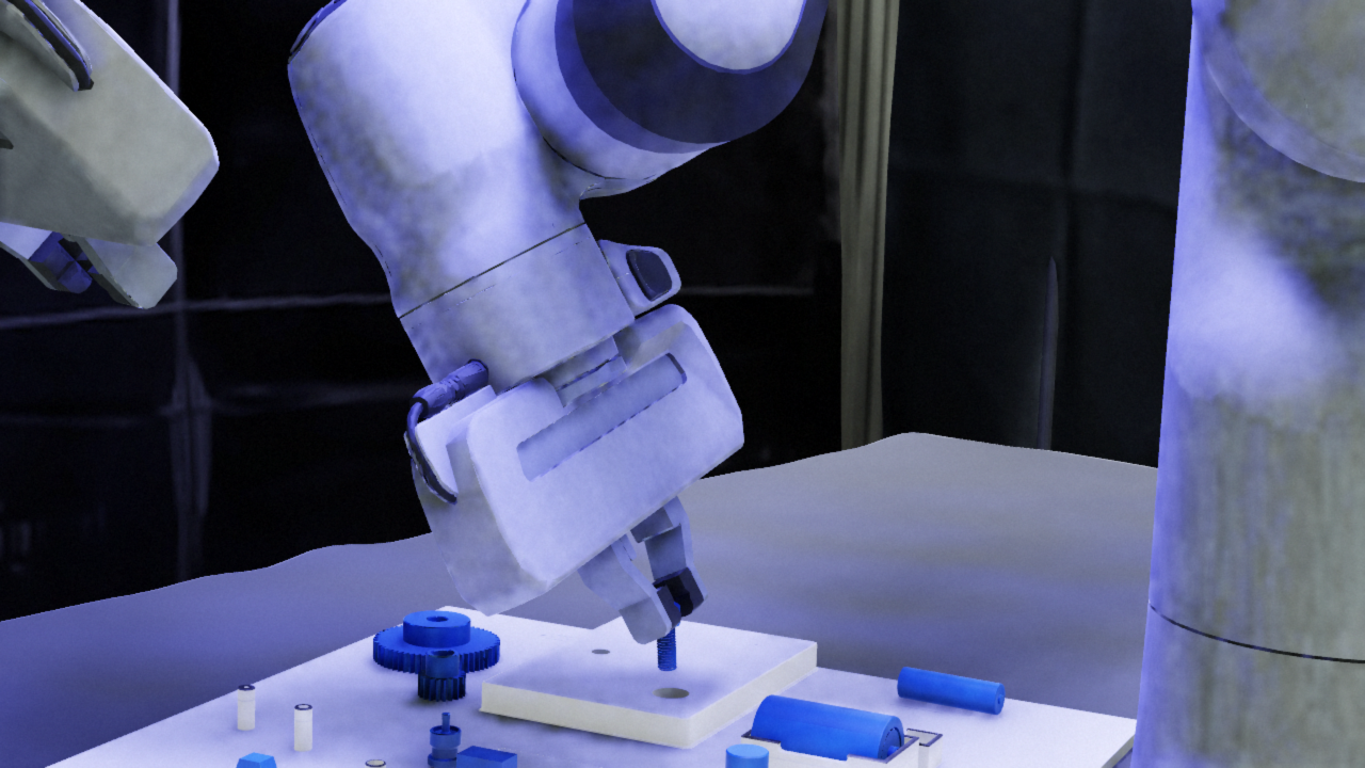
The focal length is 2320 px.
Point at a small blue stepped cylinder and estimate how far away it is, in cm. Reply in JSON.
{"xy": [445, 742], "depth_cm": 98.0}
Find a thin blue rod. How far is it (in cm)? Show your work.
Position in the image: (957, 690)
Edge pixels: (898, 681), (1004, 700)
Size in pixels = √((1004 − 898)² + (700 − 681)²) = 108 px
True size ≈ 5.1 cm
Distance = focal length × true size ÷ size in pixels = 2320 × 5.1 ÷ 108 = 109.6 cm
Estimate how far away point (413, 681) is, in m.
1.108
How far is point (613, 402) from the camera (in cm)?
97.9
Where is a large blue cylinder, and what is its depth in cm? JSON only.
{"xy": [818, 721], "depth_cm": 96.9}
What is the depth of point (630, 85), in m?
0.888
